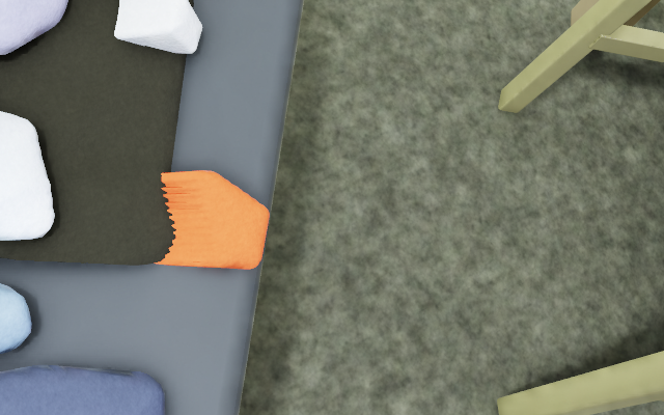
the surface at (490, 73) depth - 1.162 m
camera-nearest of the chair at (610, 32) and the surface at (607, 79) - the chair at (610, 32)
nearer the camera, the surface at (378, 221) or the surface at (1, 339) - the surface at (1, 339)
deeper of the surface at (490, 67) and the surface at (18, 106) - the surface at (490, 67)
